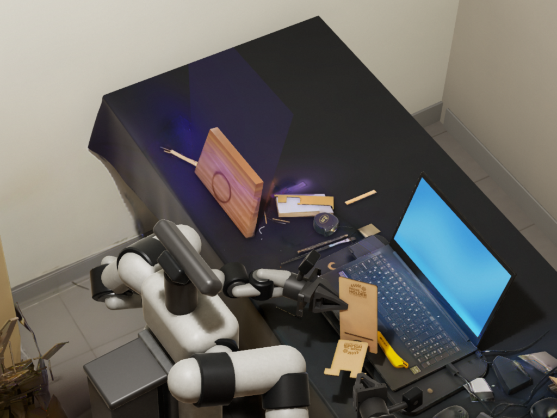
the black cables located at (x=491, y=414) depth estimate - 2.93 m
lens-to-large tan wooden panel located at (x=360, y=293) distance - 2.83 m
which farther point (x=100, y=135) or the power brick located at (x=508, y=381) - Point (x=100, y=135)
